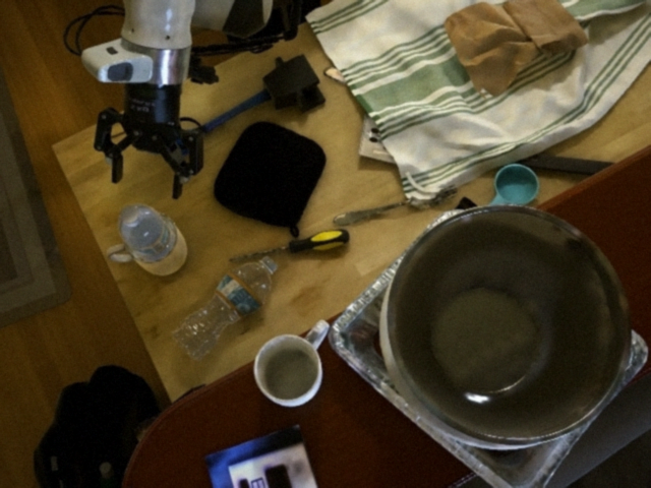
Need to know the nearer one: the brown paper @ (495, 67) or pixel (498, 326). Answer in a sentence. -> That's pixel (498, 326).
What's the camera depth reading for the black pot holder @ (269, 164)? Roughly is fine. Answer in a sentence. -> The depth is 1.2 m.
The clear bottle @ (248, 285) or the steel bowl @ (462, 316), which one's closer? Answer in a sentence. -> Pretty sure it's the steel bowl.
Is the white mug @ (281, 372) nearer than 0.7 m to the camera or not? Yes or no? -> No
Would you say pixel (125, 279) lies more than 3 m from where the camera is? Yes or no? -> No
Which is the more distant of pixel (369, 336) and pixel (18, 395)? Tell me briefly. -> Farther: pixel (18, 395)
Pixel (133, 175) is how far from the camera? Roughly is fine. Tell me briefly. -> Roughly 1.3 m from the viewpoint.
